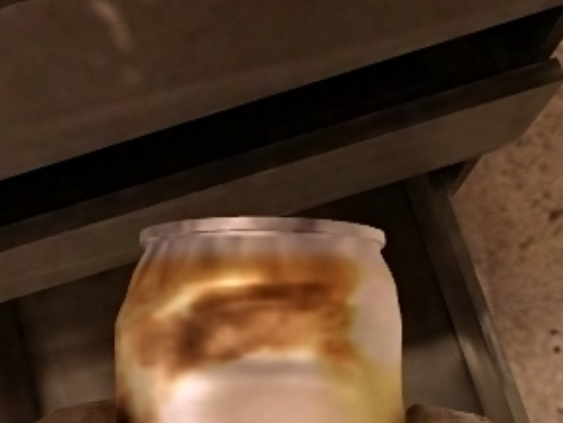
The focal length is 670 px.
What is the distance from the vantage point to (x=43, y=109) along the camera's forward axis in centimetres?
26.5

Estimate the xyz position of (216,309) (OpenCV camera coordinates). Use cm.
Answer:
(-1.2, 1.8, 12.6)

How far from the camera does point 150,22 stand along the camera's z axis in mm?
230

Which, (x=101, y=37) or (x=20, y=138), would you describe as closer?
(x=101, y=37)

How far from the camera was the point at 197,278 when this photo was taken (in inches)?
5.01

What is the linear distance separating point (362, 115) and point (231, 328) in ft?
1.106

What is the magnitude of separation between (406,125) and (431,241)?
0.343 meters

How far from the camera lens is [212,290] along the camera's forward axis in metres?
0.126

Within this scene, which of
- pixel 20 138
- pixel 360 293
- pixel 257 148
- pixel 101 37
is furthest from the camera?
pixel 257 148

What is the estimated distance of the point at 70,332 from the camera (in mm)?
781

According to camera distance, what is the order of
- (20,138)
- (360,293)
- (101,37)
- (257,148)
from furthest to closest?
(257,148) > (20,138) > (101,37) > (360,293)

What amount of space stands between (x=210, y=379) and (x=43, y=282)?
0.427 meters

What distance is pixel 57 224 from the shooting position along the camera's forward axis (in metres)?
0.420

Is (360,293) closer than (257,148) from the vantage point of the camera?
Yes

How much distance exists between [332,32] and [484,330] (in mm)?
441

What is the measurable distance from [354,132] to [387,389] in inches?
11.84

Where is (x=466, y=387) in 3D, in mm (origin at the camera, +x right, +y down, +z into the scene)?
(201, 190, 741)

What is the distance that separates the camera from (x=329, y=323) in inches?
5.10

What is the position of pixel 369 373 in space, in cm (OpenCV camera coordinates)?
(1.7, 3.2, 13.5)

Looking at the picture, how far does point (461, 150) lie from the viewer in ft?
1.691

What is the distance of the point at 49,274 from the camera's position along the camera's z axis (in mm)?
502

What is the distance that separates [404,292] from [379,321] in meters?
0.649
